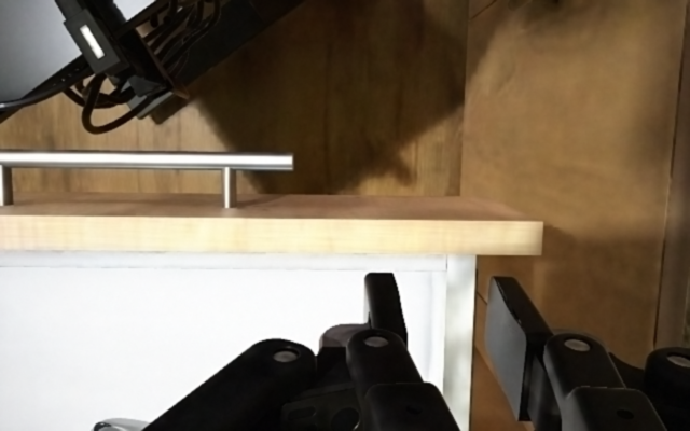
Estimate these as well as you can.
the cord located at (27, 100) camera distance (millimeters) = 370
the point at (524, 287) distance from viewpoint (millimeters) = 668
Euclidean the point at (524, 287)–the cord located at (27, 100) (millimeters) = 508
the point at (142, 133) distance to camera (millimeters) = 1104
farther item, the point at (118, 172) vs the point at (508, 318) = point at (118, 172)
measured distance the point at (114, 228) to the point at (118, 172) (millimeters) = 856
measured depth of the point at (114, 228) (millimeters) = 314
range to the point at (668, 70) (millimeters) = 384
